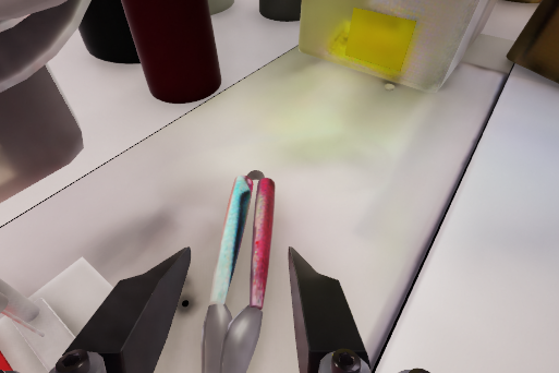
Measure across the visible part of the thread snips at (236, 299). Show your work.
Real size ≈ 2.0 cm
Edge pixels: (210, 294), (263, 305)
Size in pixels = √((263 − 210)² + (305 − 294)²) = 54 px
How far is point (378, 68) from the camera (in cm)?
23.1
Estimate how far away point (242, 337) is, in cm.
10.5
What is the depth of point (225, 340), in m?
0.104
